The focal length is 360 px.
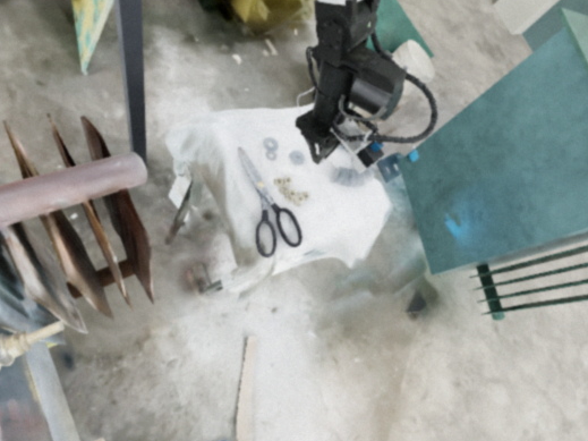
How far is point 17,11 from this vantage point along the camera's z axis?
144.3 cm

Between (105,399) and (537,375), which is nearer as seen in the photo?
(105,399)

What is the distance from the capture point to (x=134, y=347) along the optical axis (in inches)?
46.65

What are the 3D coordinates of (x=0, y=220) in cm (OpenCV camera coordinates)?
(-36.3, 0.0, 47.0)

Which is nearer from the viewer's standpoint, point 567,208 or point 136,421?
point 567,208

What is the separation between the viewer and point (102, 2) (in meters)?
1.230

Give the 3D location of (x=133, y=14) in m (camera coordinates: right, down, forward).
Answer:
(-0.337, -0.435, 0.782)

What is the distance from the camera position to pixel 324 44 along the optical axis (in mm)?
481

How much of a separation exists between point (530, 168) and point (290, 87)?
1.160 m

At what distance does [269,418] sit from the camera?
1243 mm

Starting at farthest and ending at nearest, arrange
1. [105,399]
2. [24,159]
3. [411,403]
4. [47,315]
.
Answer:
[411,403], [105,399], [47,315], [24,159]

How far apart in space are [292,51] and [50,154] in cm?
123.0

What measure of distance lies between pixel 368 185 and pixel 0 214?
0.633m

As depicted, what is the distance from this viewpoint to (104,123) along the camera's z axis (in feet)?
4.641

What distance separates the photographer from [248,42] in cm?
181.9

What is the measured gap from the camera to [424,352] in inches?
60.99

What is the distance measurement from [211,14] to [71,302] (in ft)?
4.934
